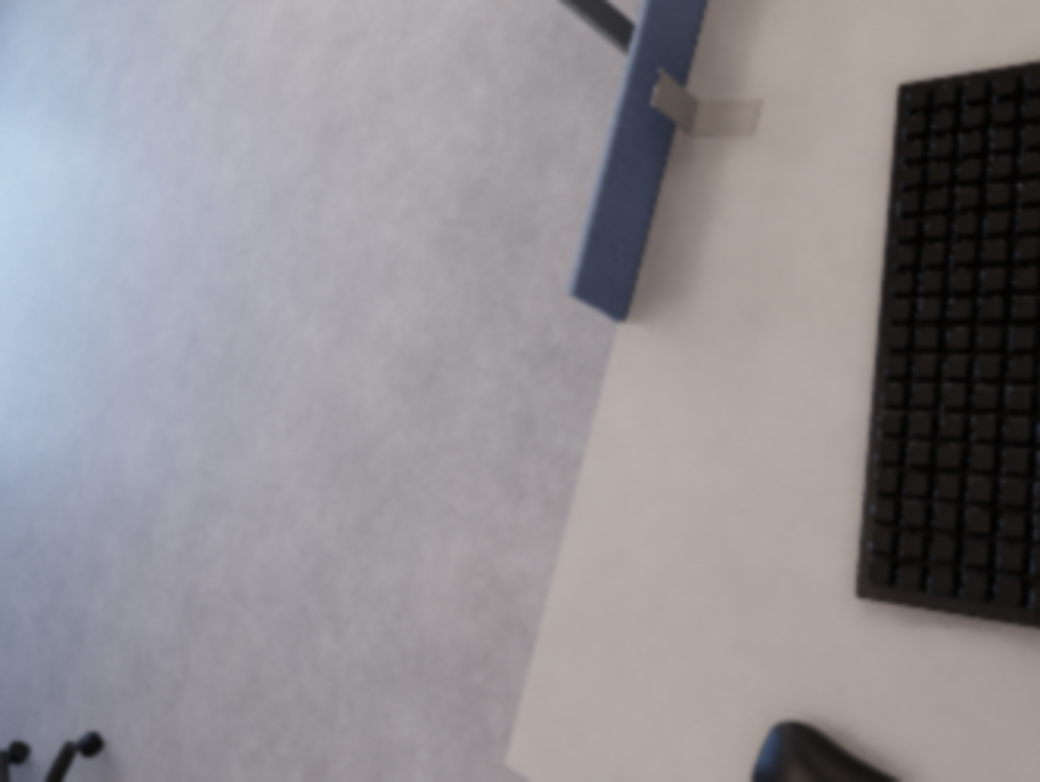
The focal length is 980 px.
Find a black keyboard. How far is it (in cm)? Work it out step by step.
Location: (997, 462)
Opposite edges: (970, 616), (992, 68)
Size in pixels = √((992 − 970)² + (616 − 68)²) = 548 px
Actual size ≈ 35.7 cm
Depth = focal length × actual size ÷ size in pixels = 980 × 35.7 ÷ 548 = 63.8 cm
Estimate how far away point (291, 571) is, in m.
2.122
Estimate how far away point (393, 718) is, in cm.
183.7
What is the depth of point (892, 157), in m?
0.691
